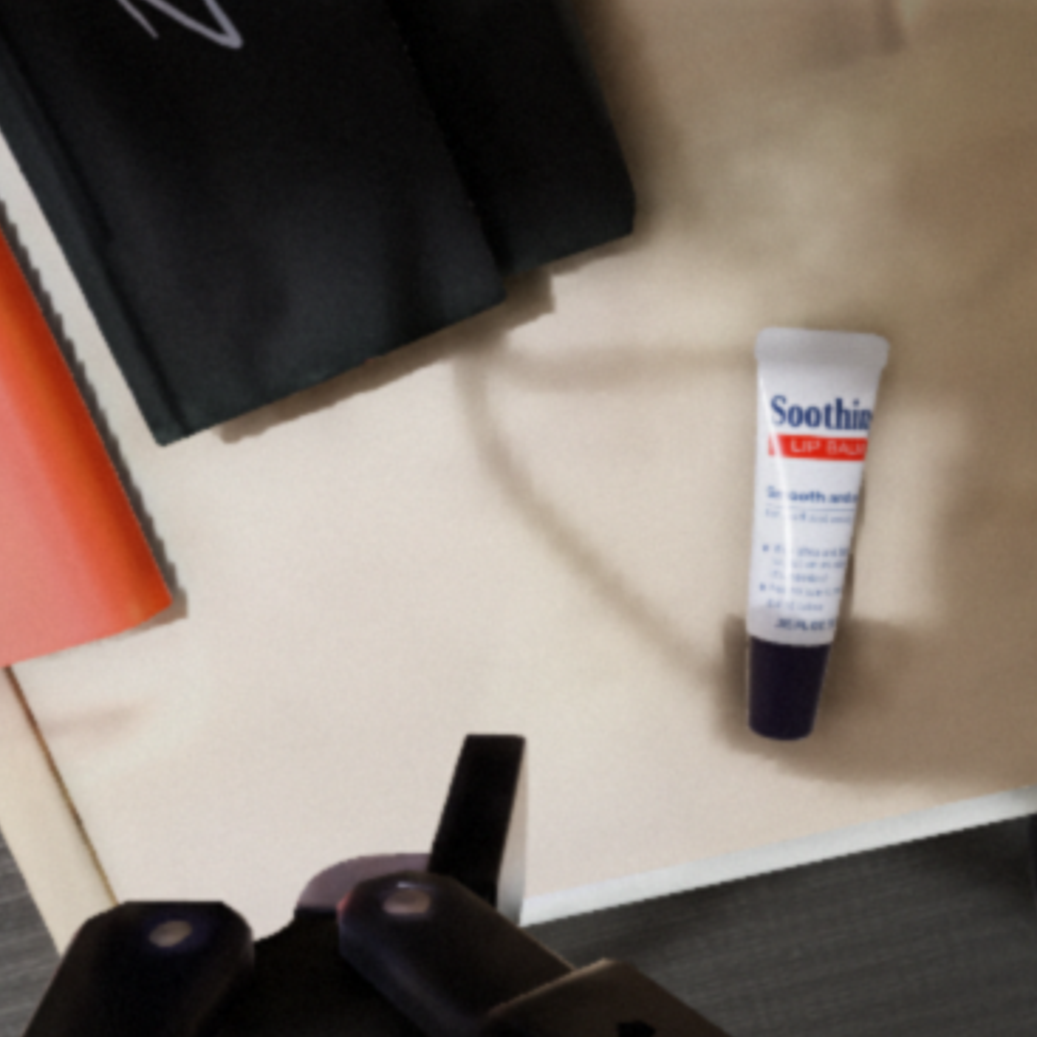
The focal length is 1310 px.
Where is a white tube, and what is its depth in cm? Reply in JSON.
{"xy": [803, 577], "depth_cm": 26.8}
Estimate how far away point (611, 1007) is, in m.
0.092
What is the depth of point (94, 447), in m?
0.271
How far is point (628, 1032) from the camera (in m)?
0.091
